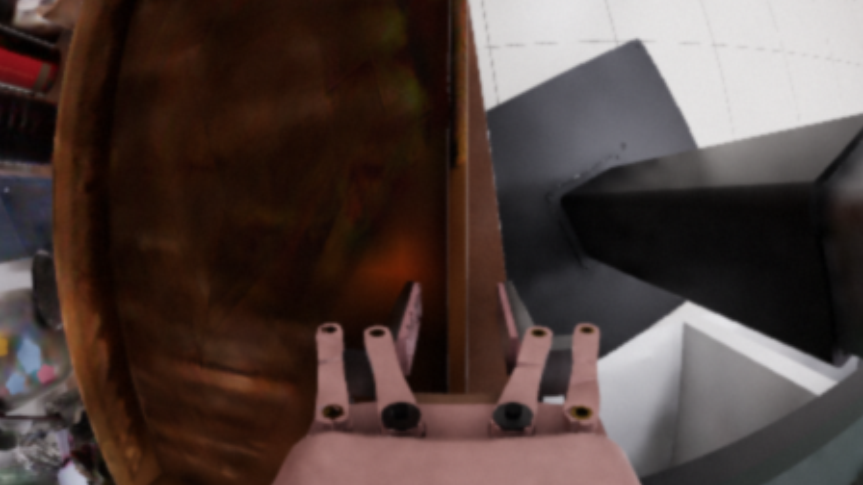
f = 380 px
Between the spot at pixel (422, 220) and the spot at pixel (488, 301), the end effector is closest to the spot at pixel (422, 220).
